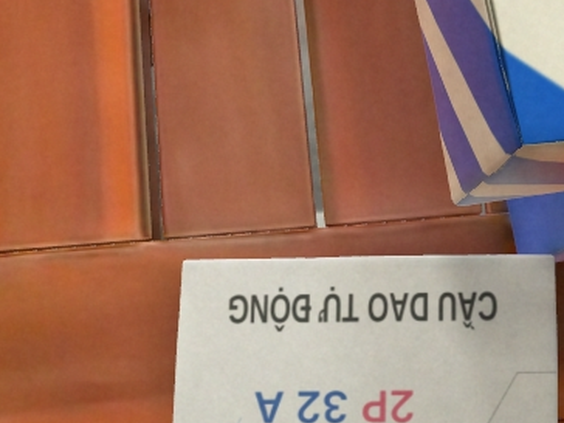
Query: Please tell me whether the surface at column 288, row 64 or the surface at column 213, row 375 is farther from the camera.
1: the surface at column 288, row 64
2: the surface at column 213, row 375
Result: 1
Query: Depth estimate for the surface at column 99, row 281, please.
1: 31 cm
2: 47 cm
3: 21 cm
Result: 3
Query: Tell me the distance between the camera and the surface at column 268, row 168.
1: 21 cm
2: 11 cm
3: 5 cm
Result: 1
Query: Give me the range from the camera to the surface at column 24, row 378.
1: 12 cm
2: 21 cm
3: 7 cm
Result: 2
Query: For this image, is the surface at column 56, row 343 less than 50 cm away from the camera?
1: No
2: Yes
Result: 2
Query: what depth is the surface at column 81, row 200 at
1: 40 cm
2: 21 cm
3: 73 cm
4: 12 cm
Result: 2
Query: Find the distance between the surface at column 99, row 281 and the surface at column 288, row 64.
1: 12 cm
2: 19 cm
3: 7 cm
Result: 3
